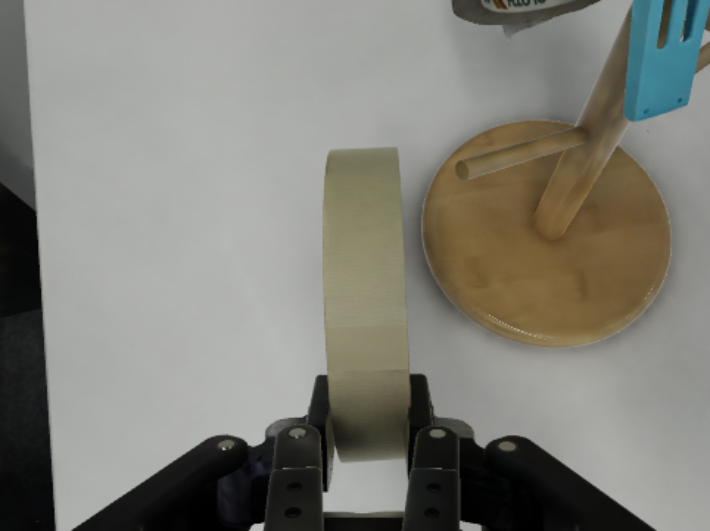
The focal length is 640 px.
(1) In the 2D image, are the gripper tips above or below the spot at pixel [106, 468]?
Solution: above
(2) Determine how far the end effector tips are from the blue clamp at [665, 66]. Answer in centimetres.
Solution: 14.5 centimeters
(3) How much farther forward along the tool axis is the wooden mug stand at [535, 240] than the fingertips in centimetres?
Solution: 20.5 centimeters
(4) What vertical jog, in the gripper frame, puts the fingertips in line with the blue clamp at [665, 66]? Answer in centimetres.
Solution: up by 11.1 centimeters
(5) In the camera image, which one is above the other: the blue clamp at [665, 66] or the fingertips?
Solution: the blue clamp at [665, 66]
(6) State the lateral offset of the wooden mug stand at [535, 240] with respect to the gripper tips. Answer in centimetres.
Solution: right by 10.1 centimeters
